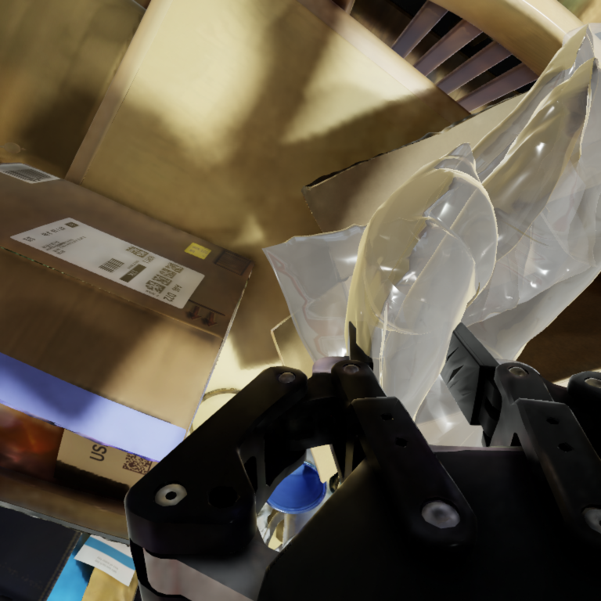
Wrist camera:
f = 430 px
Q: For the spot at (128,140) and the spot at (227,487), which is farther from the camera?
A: The spot at (128,140)
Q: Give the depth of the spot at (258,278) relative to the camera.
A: 0.619 m
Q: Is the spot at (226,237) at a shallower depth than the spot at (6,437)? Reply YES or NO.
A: NO
